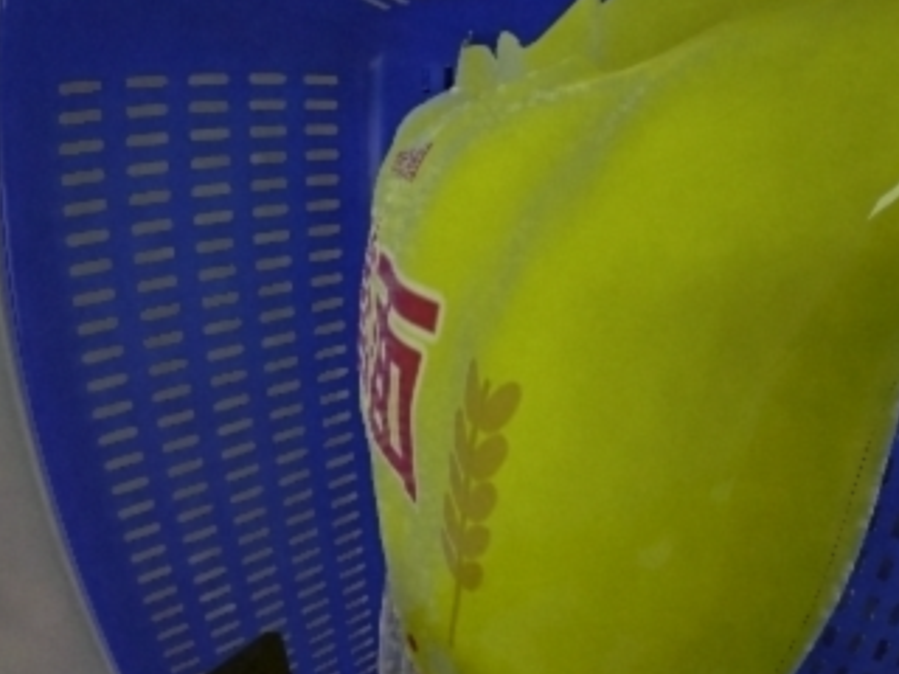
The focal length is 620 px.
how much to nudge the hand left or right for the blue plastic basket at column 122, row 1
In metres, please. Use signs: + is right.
-0.081
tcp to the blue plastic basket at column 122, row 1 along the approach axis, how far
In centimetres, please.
5.9
